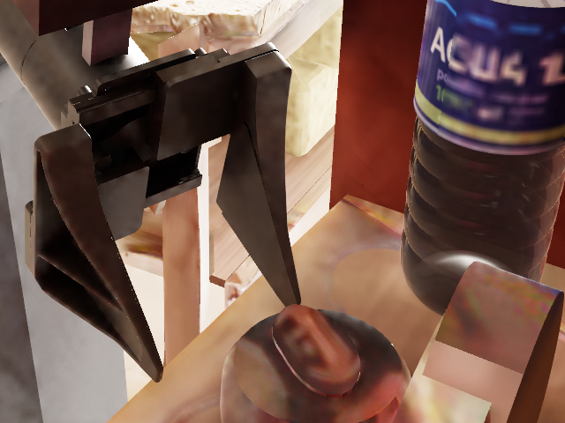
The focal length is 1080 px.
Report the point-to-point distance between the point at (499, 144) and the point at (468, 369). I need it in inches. roughly 4.8 in
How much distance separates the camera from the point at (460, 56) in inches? roughly 17.8 in
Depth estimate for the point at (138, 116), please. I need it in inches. roughly 19.6 in
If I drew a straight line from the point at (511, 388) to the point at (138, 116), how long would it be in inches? roughly 8.5 in
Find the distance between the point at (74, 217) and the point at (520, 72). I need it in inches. roughly 7.7 in
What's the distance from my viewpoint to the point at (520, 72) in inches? roughly 17.5 in
